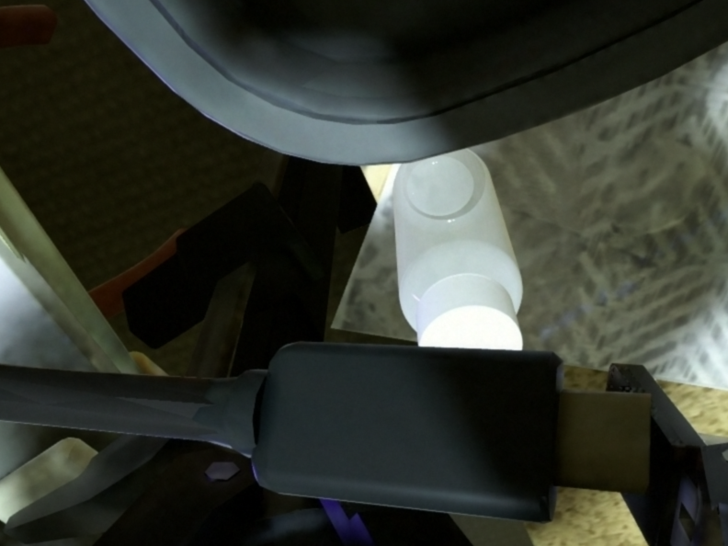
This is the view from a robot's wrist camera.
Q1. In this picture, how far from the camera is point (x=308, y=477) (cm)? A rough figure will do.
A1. 7 cm

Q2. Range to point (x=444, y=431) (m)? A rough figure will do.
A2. 0.07 m

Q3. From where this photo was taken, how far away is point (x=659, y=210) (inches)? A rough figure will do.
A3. 11 in

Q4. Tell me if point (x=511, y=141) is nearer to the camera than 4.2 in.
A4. Nope

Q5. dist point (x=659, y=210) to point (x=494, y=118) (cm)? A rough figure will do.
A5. 15 cm

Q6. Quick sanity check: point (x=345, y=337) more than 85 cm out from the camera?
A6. Yep

